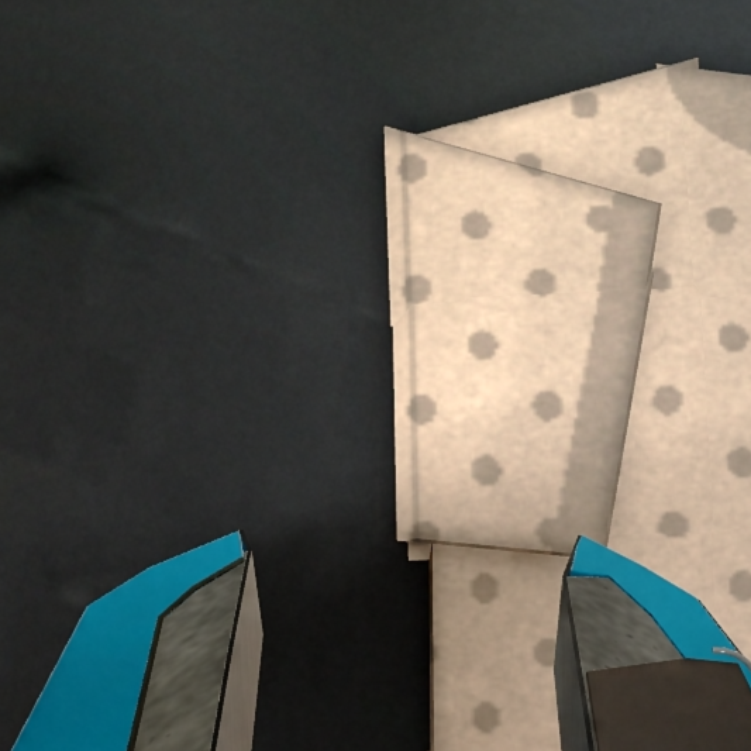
L/R of the spot at pixel <182, 503> w.r.t. gripper = left
fingertip-to-spot at pixel <443, 264> lateral offset = right by 0.2 inches
Up/down to aim the jaws at the spot at pixel <443, 264> (camera frame) = up
jaw tips to the spot at pixel <182, 503> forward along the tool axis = 4.2 inches
the spot at pixel <443, 264> forward distance from tips along the tool axis = 5.0 inches
